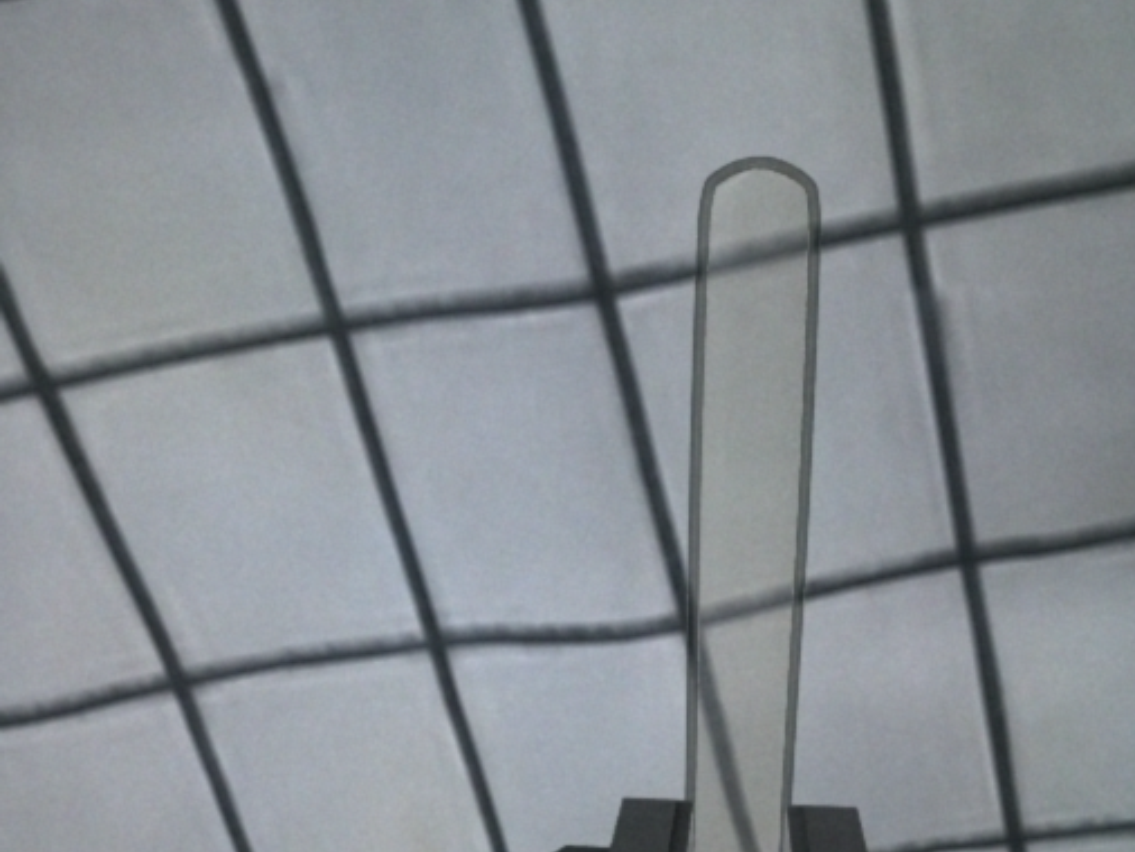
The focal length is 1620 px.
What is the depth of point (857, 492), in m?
0.211
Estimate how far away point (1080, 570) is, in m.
0.216
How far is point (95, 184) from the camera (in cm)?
19.7
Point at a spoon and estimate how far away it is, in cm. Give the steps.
Position in the image: (739, 568)
Endpoints: (686, 602), (804, 607)
Size in pixels = sqrt((804 - 686)**2 + (607 - 602)**2) = 118 px
Real size ~ 1.0 cm
Depth = focal length * real size / size in pixels = 1620 * 1.0 / 118 = 13.7 cm
